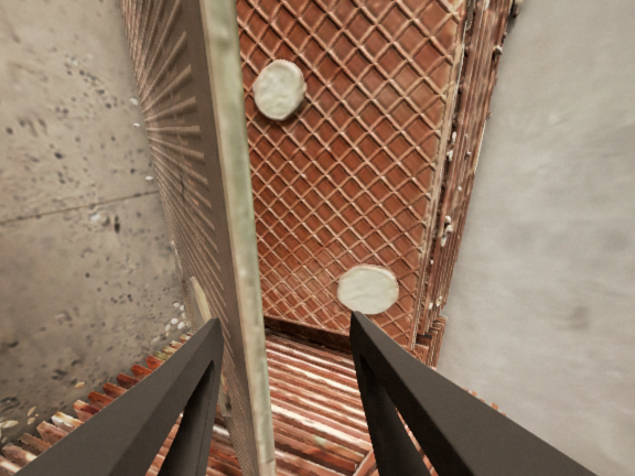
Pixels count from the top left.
Between pixel column 307, row 300 and the tile at column 331, row 460, the object deeper in the scene is pixel column 307, row 300.
Measured point to point, the tile at column 331, row 460 and pixel column 307, row 300 are 13 cm apart.
Of pixel column 41, row 114 and pixel column 401, row 343, the more distant from the viewpoint is pixel column 401, row 343.
